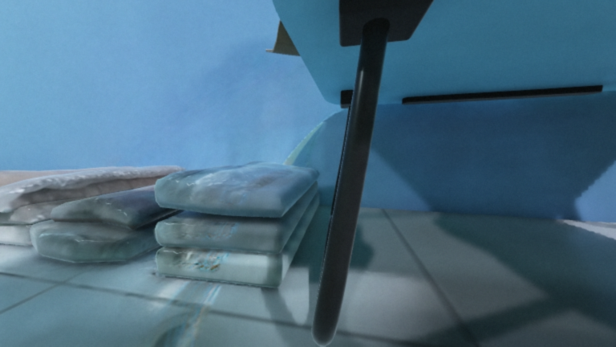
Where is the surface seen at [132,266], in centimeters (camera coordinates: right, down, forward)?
(-22.4, 11.8, 23.6)

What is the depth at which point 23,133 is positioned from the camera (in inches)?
28.46

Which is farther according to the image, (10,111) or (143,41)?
(10,111)

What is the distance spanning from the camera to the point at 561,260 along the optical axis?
0.241 m

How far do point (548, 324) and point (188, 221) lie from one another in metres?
0.347

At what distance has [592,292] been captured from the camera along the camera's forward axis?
0.615ft

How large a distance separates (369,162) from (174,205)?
0.387m

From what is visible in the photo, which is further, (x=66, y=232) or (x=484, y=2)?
(x=66, y=232)

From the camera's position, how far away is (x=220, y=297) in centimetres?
18.5

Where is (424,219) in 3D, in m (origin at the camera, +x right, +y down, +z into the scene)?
(0.241, 0.095, 0.381)

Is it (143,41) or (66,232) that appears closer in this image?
(66,232)

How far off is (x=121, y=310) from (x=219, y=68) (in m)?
0.532

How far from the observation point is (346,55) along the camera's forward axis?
7.82 inches

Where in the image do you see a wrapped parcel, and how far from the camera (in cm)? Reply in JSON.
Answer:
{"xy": [285, 189], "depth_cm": 22.0}

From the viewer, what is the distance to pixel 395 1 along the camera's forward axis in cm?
9.8

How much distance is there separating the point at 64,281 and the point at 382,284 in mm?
357

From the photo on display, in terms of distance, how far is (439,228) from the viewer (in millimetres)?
339

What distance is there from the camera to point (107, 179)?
368 millimetres
